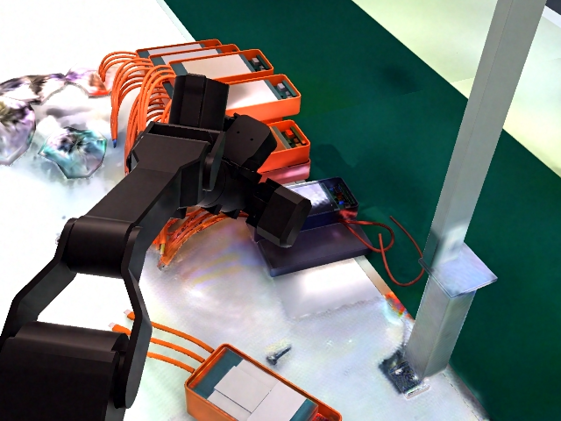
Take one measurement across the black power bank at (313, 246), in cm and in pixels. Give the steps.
Real span ~ 13.0 cm
Endpoints: (263, 259), (356, 236)
Apparent span = sqrt((356 - 263)**2 + (259 - 236)**2) = 96 px
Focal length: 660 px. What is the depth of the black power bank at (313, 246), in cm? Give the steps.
Distance = focal length * real span / apparent span = 660 * 13.0 / 96 = 89.4 cm
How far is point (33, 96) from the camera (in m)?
1.04
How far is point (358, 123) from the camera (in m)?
1.10
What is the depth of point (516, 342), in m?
0.80
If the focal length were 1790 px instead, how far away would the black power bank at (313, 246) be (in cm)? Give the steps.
Distance = focal length * real span / apparent span = 1790 * 13.0 / 96 = 242.4 cm
